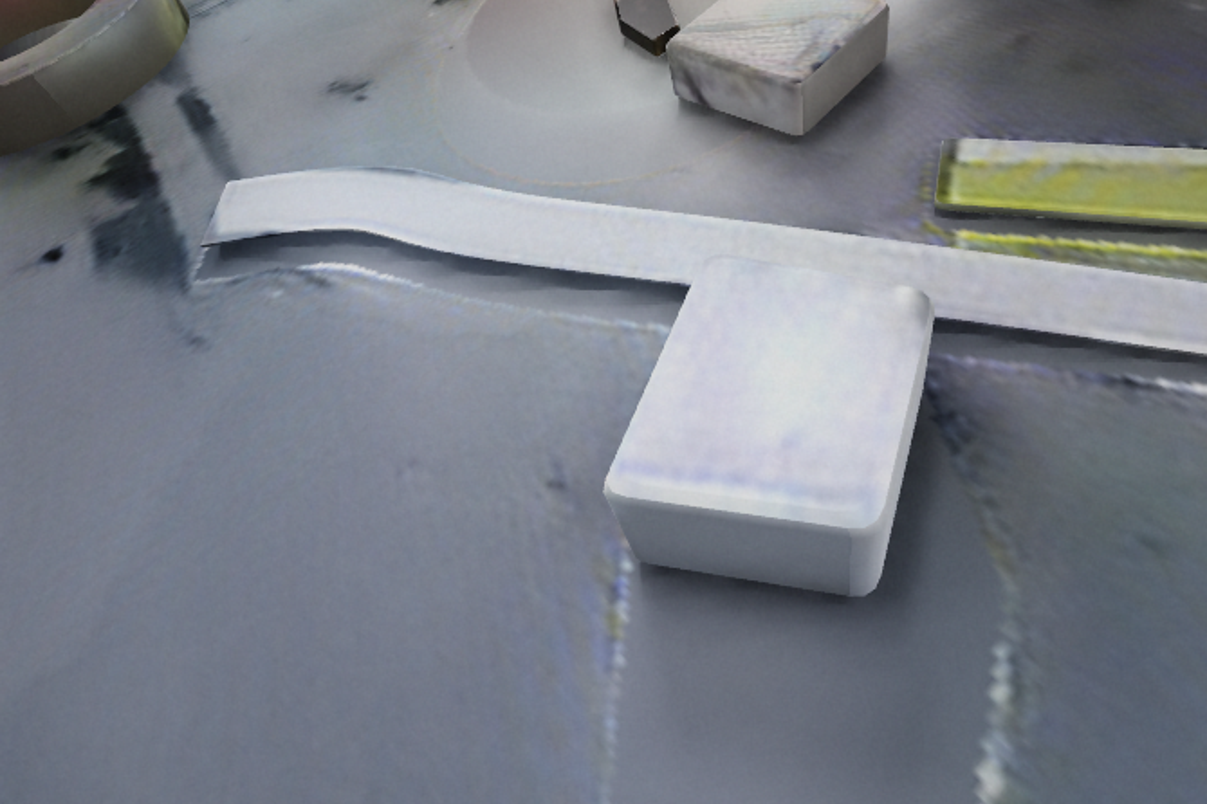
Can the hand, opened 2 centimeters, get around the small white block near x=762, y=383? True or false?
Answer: False.
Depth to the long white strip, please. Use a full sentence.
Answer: The camera is separated from the long white strip by 20.5 centimeters.
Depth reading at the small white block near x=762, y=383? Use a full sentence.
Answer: The estimated depth of the small white block near x=762, y=383 from the camera is 13.8 centimeters.
